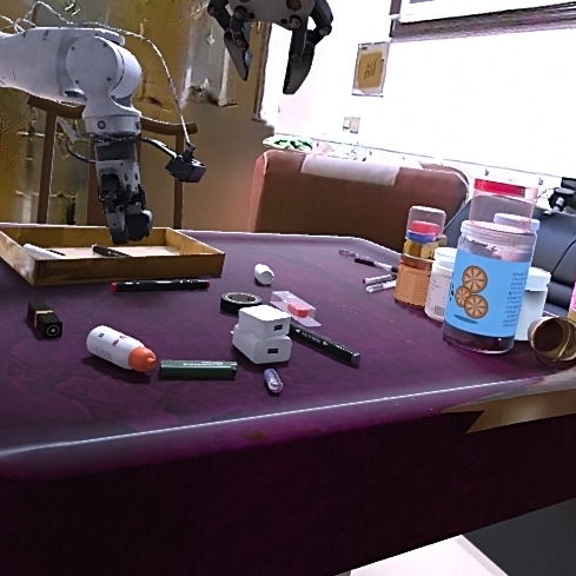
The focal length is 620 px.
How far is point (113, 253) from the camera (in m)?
1.04
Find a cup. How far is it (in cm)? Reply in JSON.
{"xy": [558, 346], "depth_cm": 90.3}
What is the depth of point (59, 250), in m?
1.05
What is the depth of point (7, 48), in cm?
93.3
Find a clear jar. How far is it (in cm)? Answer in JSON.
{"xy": [480, 302], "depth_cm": 84.8}
